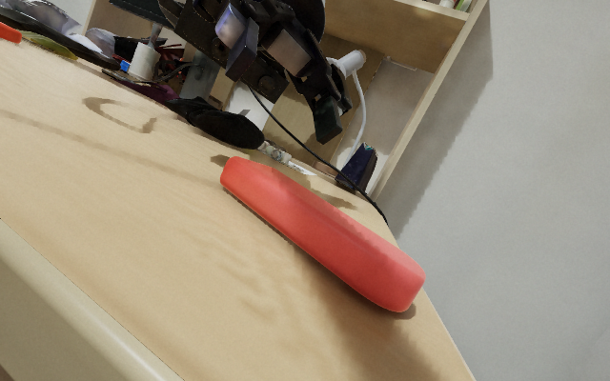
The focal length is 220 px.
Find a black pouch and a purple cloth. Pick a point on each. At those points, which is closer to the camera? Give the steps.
Black pouch: pixel (200, 117), depth ≈ 29.9 cm
Purple cloth: pixel (158, 94), depth ≈ 48.6 cm
Comparison: 29.9 < 48.6
Closer: black pouch
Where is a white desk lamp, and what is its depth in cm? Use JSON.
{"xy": [343, 65], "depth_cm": 63.0}
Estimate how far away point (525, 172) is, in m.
0.674
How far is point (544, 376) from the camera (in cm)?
67.6
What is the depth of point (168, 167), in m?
0.113
